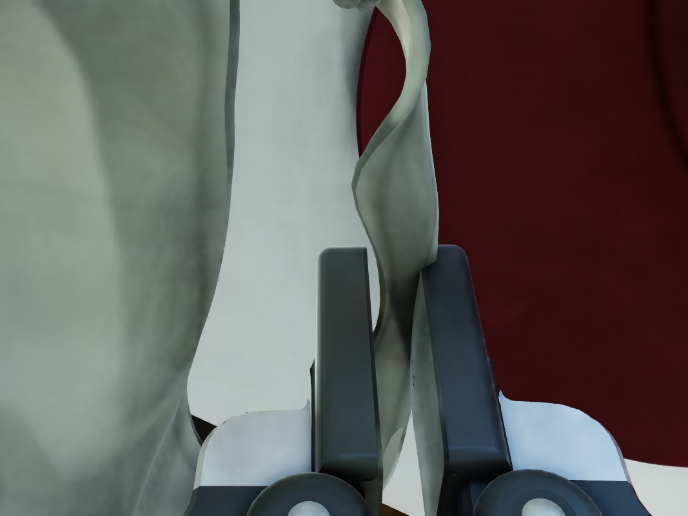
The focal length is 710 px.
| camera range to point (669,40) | 5.6 inches. |
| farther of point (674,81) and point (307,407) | Point (674,81). |
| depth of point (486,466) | 2.8 inches. |
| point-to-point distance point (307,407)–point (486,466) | 0.8 inches. |
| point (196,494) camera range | 2.8 inches. |
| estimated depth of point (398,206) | 3.2 inches. |
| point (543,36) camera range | 5.8 inches. |
